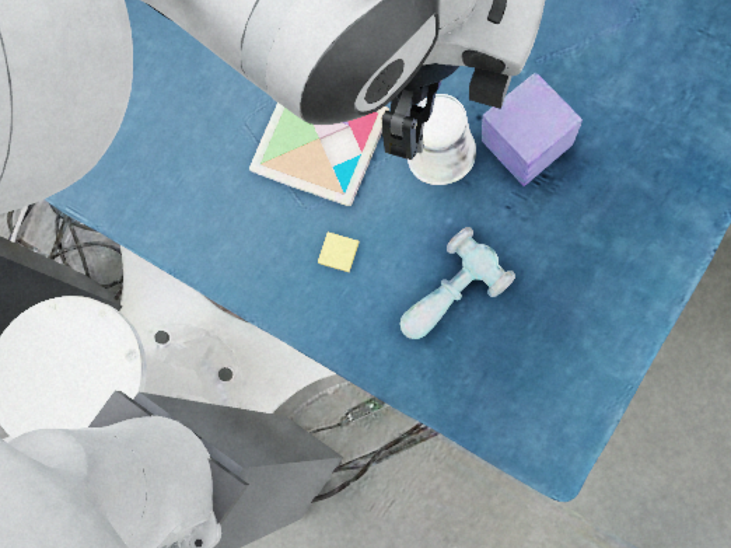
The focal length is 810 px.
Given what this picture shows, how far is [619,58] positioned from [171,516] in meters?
0.666

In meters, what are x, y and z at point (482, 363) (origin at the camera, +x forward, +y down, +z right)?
(0.835, 0.094, 0.122)

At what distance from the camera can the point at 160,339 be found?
1523mm

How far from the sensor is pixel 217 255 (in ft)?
2.927

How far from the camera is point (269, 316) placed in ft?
2.859

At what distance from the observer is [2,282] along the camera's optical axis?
3.952ft

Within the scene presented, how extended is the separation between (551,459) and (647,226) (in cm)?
26.7

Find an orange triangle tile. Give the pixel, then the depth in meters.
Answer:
(298, 163), 0.894 meters

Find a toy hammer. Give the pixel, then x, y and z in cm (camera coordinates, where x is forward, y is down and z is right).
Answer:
[416,316], at (82.2, 4.3, 5.3)

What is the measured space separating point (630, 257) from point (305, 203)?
0.355m

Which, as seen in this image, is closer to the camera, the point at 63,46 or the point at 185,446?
the point at 63,46

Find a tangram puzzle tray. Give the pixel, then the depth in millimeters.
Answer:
(340,149), 899 millimeters

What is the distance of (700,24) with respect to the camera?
885 mm

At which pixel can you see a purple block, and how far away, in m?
(532,124), 0.811 m

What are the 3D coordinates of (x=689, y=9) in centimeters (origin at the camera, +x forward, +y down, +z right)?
(89.0, -29.8, 36.5)

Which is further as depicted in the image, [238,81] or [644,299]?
[238,81]

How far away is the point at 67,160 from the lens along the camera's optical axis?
0.937 ft

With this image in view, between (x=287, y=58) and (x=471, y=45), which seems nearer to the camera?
(x=287, y=58)

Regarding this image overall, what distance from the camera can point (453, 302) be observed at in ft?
2.795

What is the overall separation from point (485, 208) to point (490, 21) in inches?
13.36

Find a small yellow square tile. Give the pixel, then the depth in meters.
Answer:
(336,247), 0.873 meters

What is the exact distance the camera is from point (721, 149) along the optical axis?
85.3 cm
